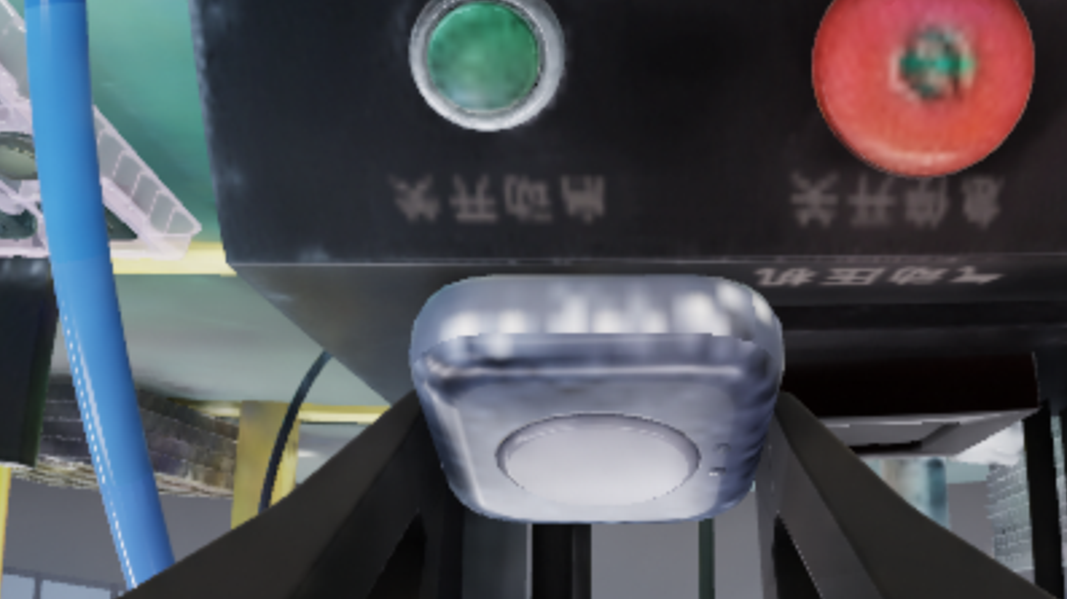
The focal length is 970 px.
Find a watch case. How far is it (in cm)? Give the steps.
Position in the image: (678, 441)
Edge pixels: (419, 398), (776, 398)
Size in the image = 776 - 419 = 357 px
Real size ≈ 3.7 cm
Depth = focal length * real size / size in the image = 970 * 3.7 / 357 = 10.1 cm
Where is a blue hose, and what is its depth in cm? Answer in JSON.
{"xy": [55, 89], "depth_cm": 11.7}
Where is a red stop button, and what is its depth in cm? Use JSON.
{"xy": [915, 41], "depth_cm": 15.6}
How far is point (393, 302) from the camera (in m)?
0.22
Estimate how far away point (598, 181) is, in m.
0.18
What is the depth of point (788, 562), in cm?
10.1
